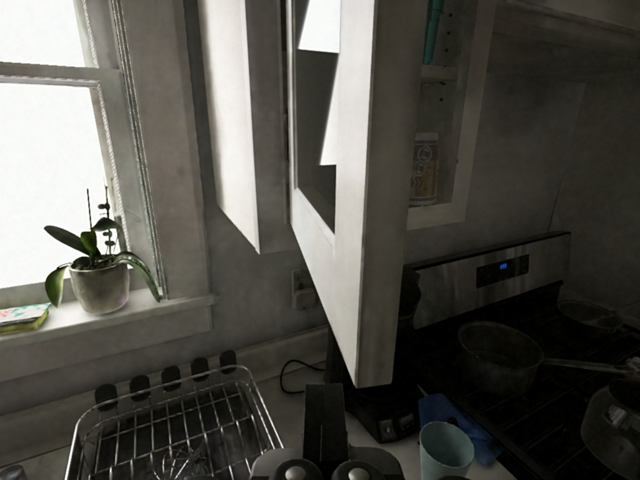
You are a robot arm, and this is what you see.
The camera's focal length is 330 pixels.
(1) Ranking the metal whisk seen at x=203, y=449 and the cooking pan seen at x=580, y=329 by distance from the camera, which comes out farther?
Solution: The cooking pan
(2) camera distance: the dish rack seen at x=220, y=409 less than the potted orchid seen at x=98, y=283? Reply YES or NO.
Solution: NO
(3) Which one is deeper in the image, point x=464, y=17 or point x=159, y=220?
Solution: Point x=159, y=220
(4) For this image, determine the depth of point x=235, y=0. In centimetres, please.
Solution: 38.6 centimetres
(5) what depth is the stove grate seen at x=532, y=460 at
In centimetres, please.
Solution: 63.3 centimetres
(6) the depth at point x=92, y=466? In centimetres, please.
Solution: 61.5 centimetres
